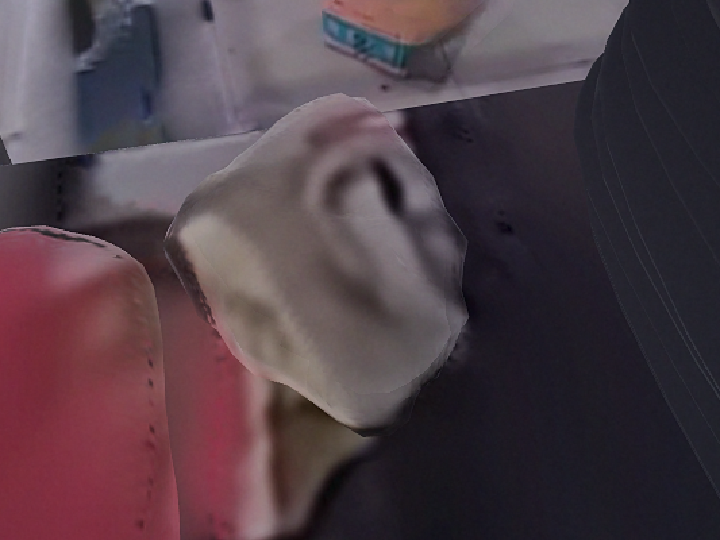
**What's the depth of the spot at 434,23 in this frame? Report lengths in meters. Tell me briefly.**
Approximately 1.314 metres.

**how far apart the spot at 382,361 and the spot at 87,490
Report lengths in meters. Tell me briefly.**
Estimated: 0.054 metres.

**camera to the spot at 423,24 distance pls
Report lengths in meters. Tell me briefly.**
Estimated at 1.312 metres.

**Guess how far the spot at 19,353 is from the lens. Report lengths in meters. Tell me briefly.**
Approximately 0.095 metres.

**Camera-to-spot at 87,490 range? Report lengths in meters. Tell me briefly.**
I'd estimate 0.086 metres.

